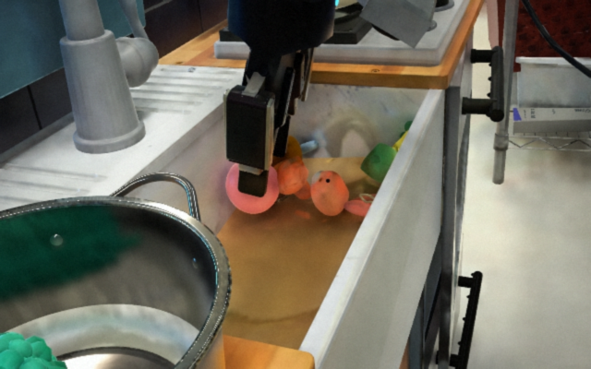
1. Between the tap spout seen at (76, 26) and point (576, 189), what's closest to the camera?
the tap spout seen at (76, 26)
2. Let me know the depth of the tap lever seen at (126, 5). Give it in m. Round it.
around 0.44 m
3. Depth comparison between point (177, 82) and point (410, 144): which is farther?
point (177, 82)
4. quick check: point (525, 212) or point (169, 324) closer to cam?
point (169, 324)
